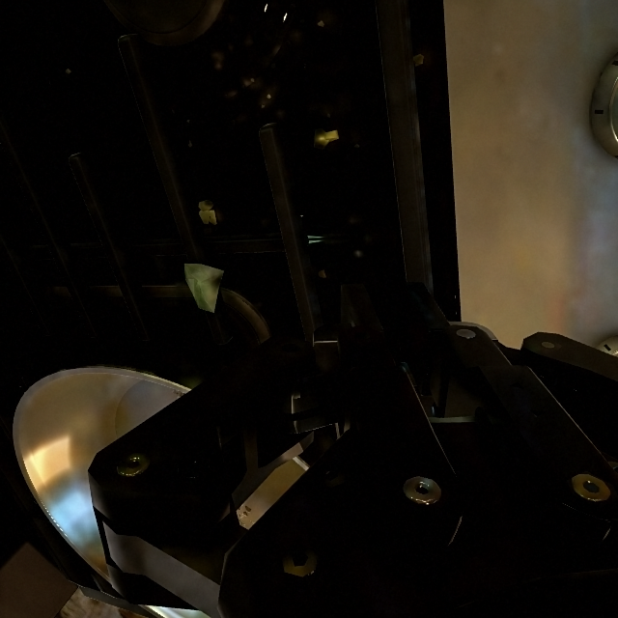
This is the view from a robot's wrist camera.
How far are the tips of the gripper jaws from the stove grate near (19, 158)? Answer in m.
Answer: 0.237m
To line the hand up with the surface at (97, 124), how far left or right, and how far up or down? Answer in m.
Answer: 0.148m to the left; 0.048m up
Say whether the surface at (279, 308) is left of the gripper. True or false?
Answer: true
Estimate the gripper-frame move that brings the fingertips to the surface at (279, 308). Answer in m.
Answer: 0.039m to the left; 0.059m down; 0.135m forward
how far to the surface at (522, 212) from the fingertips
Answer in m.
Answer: 0.084m
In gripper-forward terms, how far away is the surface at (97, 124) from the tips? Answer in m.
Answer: 0.175m
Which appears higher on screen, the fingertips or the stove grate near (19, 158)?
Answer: the stove grate near (19, 158)
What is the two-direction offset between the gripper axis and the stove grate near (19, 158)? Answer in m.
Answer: 0.184m to the left; 0.032m up
